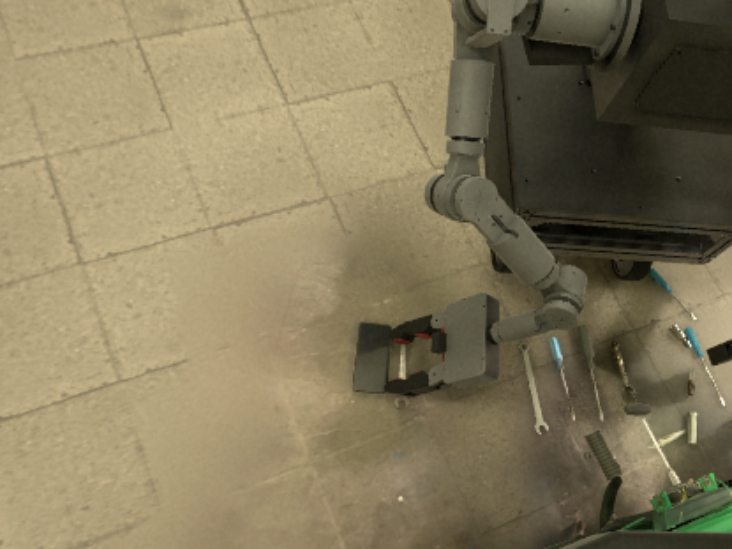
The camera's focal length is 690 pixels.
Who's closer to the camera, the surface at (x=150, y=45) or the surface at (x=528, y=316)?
surface at (x=528, y=316)
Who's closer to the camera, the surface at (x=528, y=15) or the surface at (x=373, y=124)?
surface at (x=528, y=15)
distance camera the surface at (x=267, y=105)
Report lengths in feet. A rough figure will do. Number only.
6
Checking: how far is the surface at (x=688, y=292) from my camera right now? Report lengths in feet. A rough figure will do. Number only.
6
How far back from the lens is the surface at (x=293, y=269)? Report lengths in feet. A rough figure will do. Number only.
5
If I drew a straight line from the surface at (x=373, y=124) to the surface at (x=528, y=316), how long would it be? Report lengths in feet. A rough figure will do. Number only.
3
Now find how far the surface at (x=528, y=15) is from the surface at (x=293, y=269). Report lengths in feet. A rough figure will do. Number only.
3
